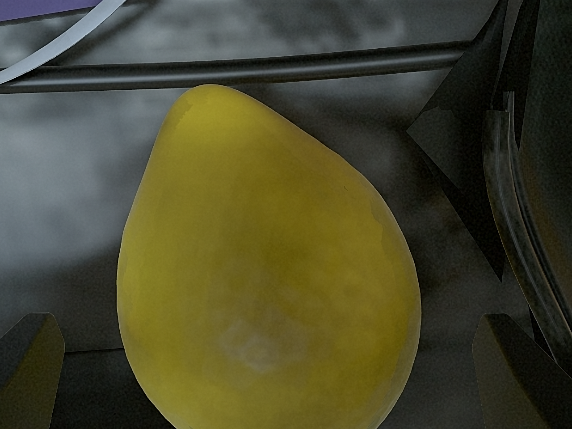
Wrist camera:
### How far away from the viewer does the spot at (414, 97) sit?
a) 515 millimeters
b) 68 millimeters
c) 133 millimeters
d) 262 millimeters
c)

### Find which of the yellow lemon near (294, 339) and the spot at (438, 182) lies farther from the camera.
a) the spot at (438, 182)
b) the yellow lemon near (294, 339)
a)

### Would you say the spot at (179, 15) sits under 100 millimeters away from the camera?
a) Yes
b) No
b)

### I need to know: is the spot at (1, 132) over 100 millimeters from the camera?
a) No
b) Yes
b)

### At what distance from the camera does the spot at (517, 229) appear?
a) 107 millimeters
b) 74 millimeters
a)

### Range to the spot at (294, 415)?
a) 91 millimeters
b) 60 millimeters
a)

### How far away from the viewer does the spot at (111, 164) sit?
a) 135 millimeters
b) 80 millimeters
a)

